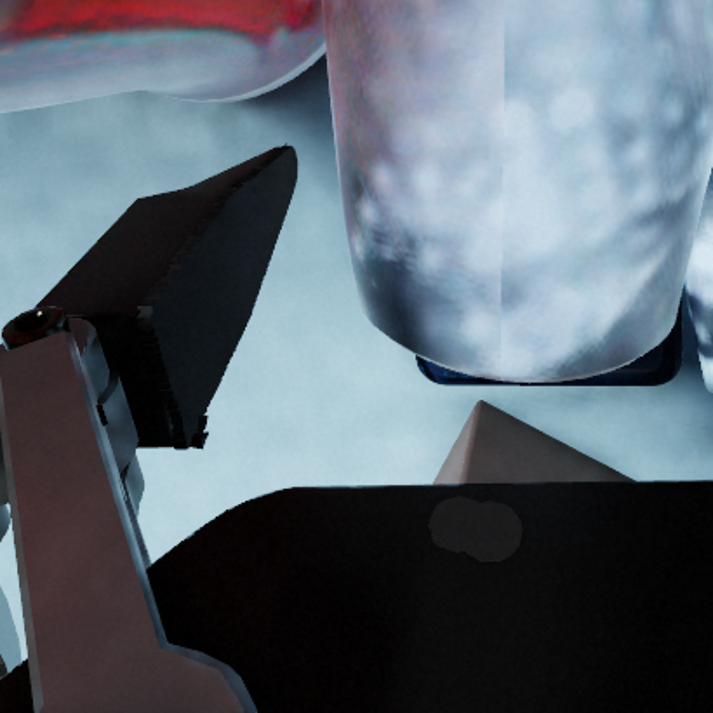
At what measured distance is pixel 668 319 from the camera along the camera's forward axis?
13.8 cm

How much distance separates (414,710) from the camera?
1.69 inches

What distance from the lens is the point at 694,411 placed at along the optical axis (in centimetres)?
19.5

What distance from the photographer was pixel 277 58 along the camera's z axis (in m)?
0.16

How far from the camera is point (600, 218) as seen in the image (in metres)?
0.11

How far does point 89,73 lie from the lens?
0.335 ft

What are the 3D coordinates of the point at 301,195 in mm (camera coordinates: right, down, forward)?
(-15, -52, 200)

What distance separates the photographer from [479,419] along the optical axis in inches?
8.05

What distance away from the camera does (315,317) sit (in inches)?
8.60

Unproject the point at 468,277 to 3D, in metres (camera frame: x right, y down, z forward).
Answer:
(0.022, -0.016, 0.120)

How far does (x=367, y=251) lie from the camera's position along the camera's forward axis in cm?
13.3

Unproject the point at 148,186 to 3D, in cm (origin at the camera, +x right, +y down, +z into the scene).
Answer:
(-6.3, -5.7, 21.4)
